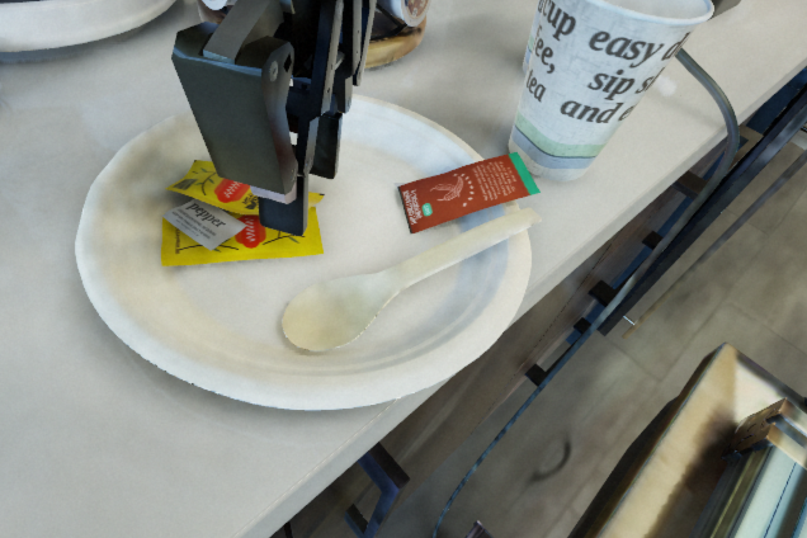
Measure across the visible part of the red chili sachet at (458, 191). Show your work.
Actual span ≈ 7.6 cm
Endpoints: (403, 210), (527, 170)
Span in the image = √((527 - 403)² + (210 - 170)²) = 130 px
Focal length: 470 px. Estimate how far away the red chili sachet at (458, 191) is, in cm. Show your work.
Depth = focal length × actual span / span in the image = 470 × 7.6 / 130 = 27.5 cm
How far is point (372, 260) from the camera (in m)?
0.25
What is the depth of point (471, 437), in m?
1.09
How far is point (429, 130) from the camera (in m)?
0.30
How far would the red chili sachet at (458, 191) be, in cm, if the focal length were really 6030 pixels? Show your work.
Depth = focal length × actual span / span in the image = 6030 × 7.6 / 130 = 352.5 cm
